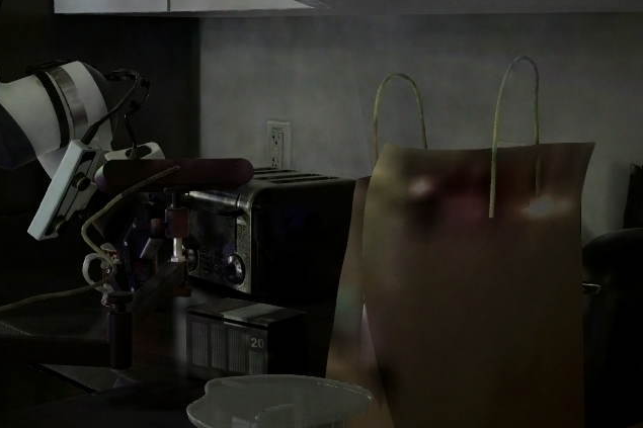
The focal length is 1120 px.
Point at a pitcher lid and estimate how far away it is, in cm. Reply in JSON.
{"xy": [331, 402], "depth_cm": 74.7}
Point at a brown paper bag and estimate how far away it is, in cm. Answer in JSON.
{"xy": [475, 225], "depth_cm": 94.1}
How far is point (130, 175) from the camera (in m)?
1.164
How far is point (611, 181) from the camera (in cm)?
156.9
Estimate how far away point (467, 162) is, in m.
0.911
